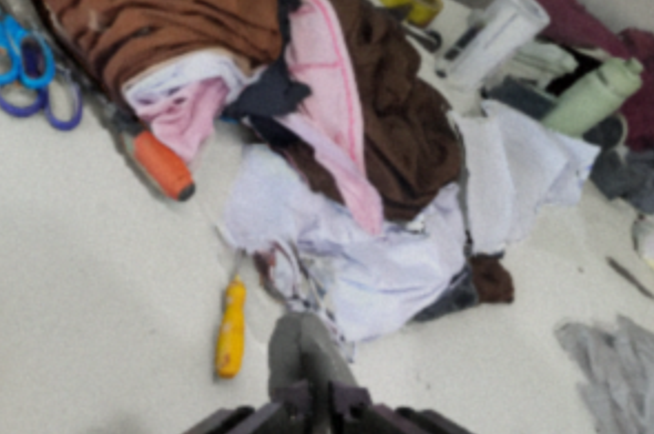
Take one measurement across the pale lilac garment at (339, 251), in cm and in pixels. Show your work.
Physical size: about 25.5 cm
Edges: (211, 225), (454, 275)
Apparent size = sqrt((454 - 211)^2 + (275 - 225)^2) = 248 px
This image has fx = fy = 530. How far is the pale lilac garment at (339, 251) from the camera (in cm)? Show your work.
Depth = focal length * physical size / apparent size = 530 * 25.5 / 248 = 54.5 cm
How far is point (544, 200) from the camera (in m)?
0.85
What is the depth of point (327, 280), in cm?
52.2
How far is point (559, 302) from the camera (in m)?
0.74
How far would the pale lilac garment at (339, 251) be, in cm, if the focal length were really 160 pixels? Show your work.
Depth = focal length * physical size / apparent size = 160 * 25.5 / 248 = 16.5 cm
